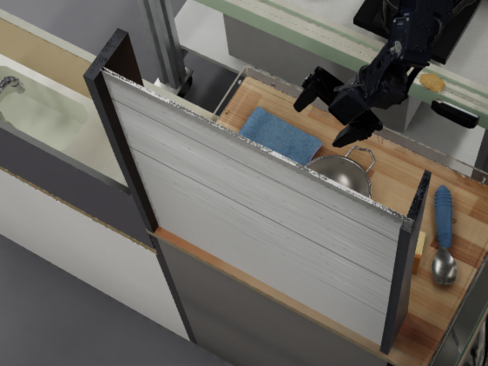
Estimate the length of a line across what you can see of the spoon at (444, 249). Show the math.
Actual span ≈ 12.8 cm
Opposite edges: (444, 186), (444, 285)
Span in the image = 285 - 186 = 99 px
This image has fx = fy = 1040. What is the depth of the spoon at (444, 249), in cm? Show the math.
Distance from the camera = focal length × actual span / span in the image = 1040 × 12.8 / 99 = 134.5 cm
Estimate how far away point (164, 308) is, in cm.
166.6
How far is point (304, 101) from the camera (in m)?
1.18
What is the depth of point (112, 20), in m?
2.09
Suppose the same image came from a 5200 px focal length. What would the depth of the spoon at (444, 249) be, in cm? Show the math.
Distance from the camera = focal length × actual span / span in the image = 5200 × 12.8 / 99 = 672.3 cm
